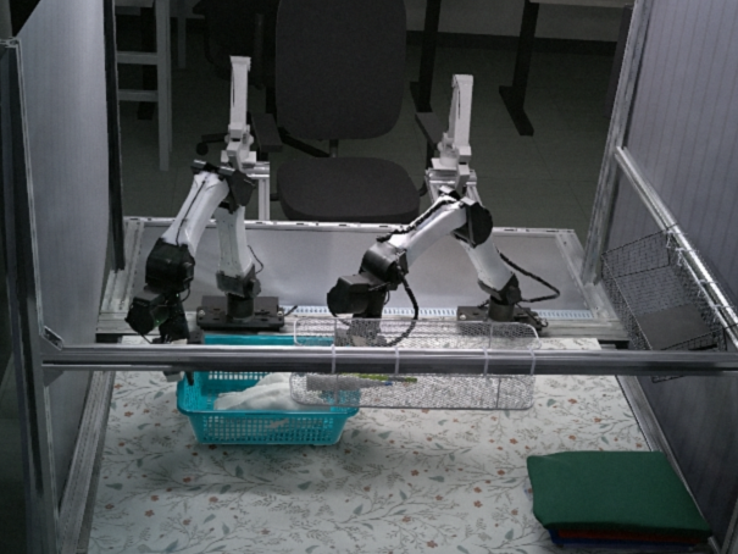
Q1. Tell me how far into the scene the teal plastic basket @ (188, 397) sits, measured from the camera. Report lengths in m.
A1. 2.18 m

Q2. Figure out whether point (598, 243) or point (90, 353) is nearer the camera.
A2. Point (90, 353)

Q3. Tell me which of point (123, 258) and point (54, 193) is more distant from the lens.
A3. Point (123, 258)

Q4. If I'm looking through this camera, how far away is point (434, 181)? Report lengths in m.
A4. 3.27 m

Q5. what is distance of point (731, 197) to the camera
Report lengths in m.
A5. 2.07 m

Q6. Point (686, 127) is how far from the camera? Report lengths in m.
A6. 2.28 m

